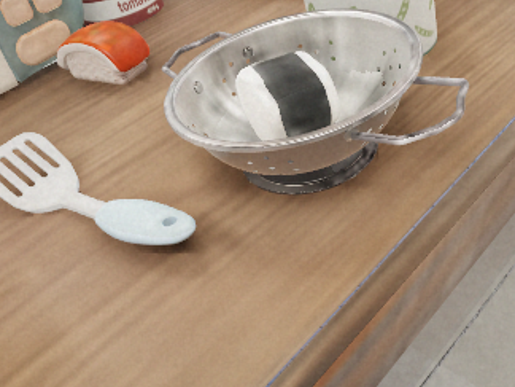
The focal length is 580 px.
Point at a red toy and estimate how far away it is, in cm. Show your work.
Pixel: (94, 46)
Opposite edges: (60, 45), (147, 57)
Apparent span = √((147 - 60)² + (57 - 45)²) = 88 px
Actual span ≈ 5.2 cm
Distance from the camera = focal length · actual span / apparent span = 580 · 5.2 / 88 = 34.3 cm
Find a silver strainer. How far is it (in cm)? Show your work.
Pixel: (325, 155)
Opposite edges: (176, 133), (417, 76)
Apparent span = √((417 - 176)² + (133 - 76)²) = 248 px
Actual span ≈ 8.3 cm
Distance from the camera = focal length · actual span / apparent span = 580 · 8.3 / 248 = 19.4 cm
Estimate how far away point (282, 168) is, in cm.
19.7
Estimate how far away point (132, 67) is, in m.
0.330
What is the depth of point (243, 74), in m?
0.226
